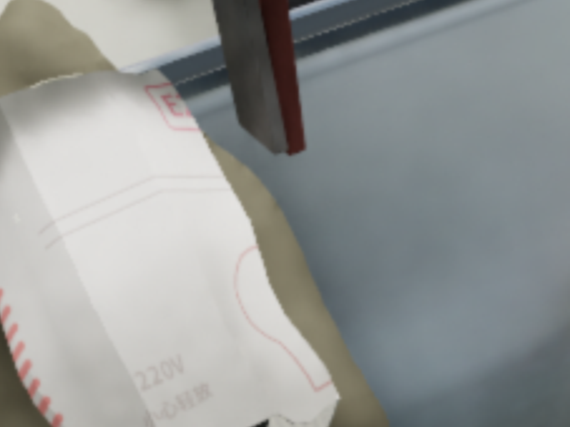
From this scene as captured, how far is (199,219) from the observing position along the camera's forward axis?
228 millimetres

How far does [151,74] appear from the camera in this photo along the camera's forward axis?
0.25m

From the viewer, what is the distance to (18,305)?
0.23 meters

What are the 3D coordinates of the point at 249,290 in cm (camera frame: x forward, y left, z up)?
(23.1, 0.7, -1.4)

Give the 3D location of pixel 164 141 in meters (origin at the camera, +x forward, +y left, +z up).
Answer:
(0.234, 0.023, 0.013)

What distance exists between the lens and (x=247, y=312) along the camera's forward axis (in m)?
0.23

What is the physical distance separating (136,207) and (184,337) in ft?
0.08

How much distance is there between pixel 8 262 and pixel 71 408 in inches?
1.17

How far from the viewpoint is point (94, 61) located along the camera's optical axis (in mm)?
307

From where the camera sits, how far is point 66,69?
0.963 feet

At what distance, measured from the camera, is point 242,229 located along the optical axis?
9.29 inches

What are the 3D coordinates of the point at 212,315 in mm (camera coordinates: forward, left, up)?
(218, 13, -18)

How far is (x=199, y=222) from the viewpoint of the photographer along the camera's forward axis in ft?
0.74

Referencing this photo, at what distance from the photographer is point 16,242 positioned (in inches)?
8.91
